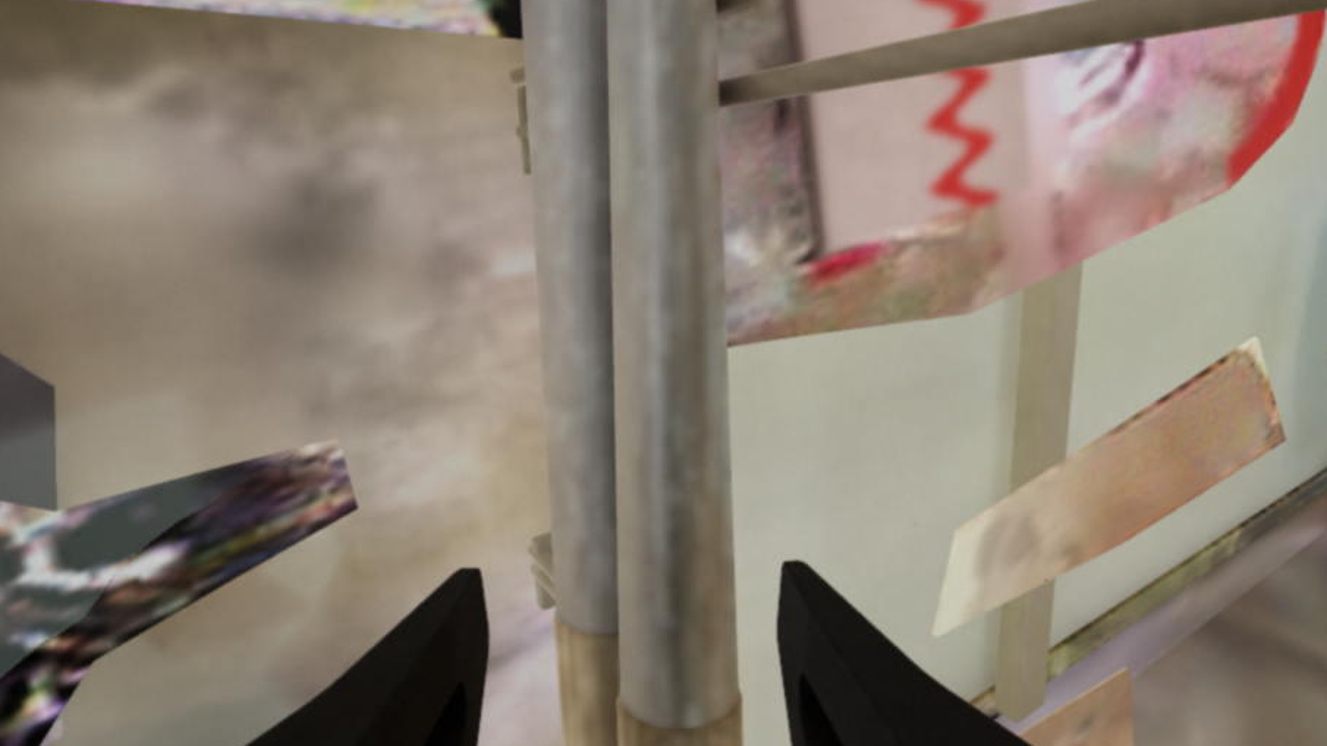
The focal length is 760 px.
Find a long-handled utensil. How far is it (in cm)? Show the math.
Location: (654, 25)
Endpoints: (613, 354), (727, 352)
Span in pixels = sqrt((727 - 613)**2 + (354 - 352)**2) = 114 px
Real span ~ 1.9 cm
Depth = focal length * real span / span in pixels = 760 * 1.9 / 114 = 12.7 cm
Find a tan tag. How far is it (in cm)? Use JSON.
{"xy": [1238, 425], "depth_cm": 25.0}
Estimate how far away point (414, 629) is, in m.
0.085
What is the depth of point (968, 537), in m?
0.174
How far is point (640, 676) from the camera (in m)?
0.131
